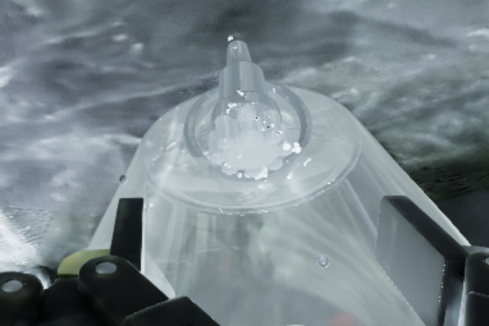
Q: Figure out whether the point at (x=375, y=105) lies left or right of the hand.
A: right
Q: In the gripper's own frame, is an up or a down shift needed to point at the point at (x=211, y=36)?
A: up
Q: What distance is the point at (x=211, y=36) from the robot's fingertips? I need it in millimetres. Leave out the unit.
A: 146
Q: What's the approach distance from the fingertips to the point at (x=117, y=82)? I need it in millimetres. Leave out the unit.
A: 163
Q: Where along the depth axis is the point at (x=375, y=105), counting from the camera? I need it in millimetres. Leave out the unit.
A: 342
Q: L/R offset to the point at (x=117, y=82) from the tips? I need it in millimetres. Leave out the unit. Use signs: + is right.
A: -54
